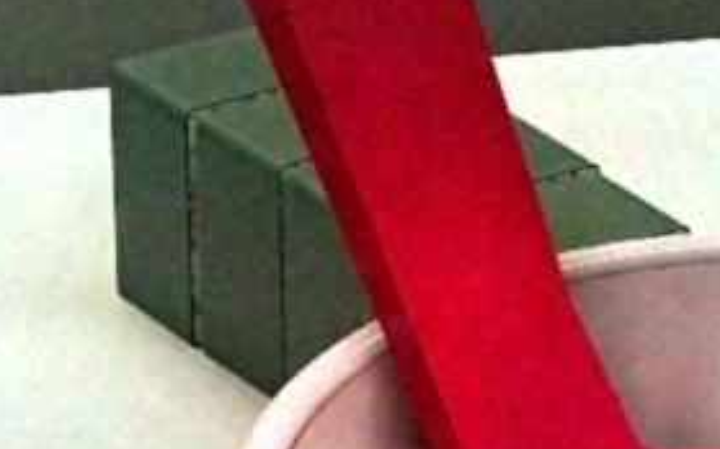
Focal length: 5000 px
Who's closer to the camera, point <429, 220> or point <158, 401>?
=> Point <429, 220>
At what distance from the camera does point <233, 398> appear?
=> 0.675 m
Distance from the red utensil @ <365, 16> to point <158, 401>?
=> 0.237 m
